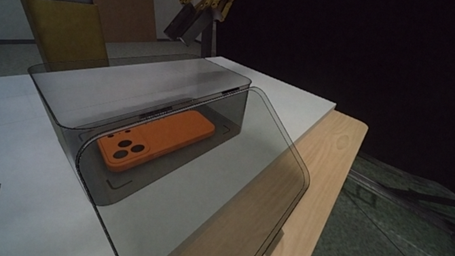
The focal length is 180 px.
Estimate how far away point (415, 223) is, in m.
0.972
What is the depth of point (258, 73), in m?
0.668
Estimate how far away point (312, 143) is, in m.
0.381
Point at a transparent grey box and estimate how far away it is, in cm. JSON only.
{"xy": [215, 137], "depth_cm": 21.6}
